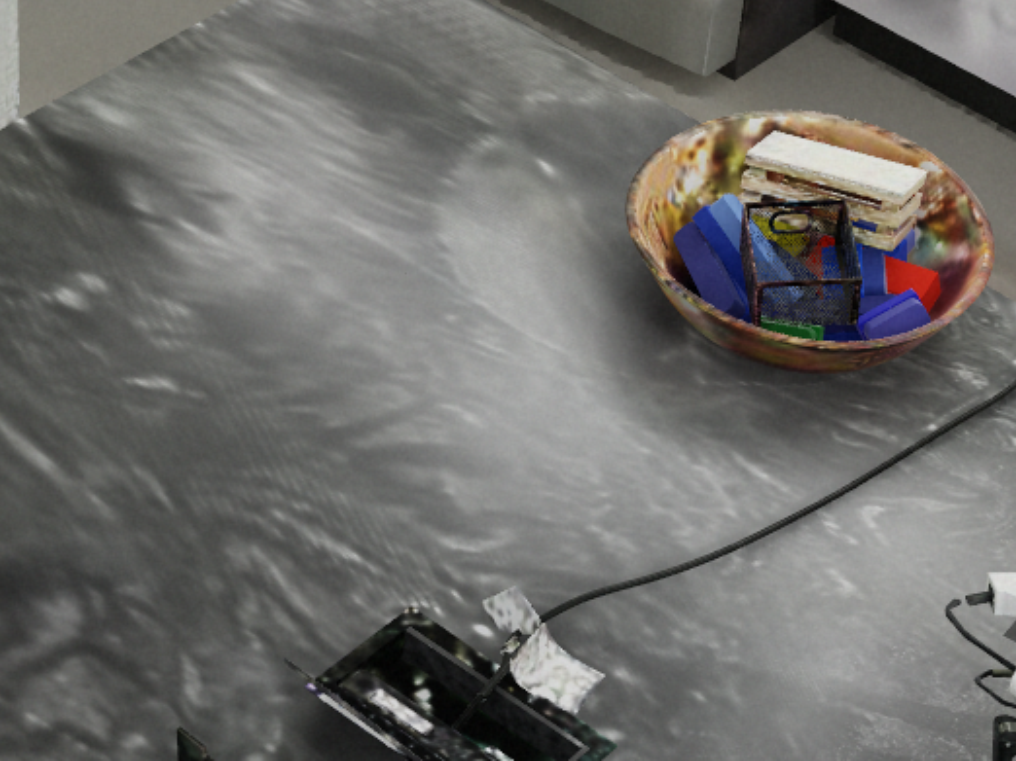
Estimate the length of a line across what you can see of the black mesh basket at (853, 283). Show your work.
Real size ≈ 11.1 cm
Opposite edges: (741, 265), (858, 261)
Size in pixels = √((858 - 741)² + (265 - 261)²) = 117 px
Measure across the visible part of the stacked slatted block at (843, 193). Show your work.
Real size ≈ 16.3 cm
Opposite edges: (749, 168), (912, 212)
Size in pixels = √((912 - 749)² + (212 - 168)²) = 169 px
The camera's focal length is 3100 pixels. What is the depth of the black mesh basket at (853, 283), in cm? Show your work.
Depth = focal length · real size / size in pixels = 3100 · 11.1 / 117 = 294.1 cm
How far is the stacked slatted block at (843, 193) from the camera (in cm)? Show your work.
Depth = focal length · real size / size in pixels = 3100 · 16.3 / 169 = 299.0 cm
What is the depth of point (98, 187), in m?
2.969
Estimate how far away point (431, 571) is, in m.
2.637
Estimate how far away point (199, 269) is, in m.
2.899
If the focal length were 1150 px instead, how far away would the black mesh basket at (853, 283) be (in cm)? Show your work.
Depth = focal length · real size / size in pixels = 1150 · 11.1 / 117 = 109.1 cm
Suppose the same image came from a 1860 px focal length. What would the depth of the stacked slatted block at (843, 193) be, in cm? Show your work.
Depth = focal length · real size / size in pixels = 1860 · 16.3 / 169 = 179.4 cm
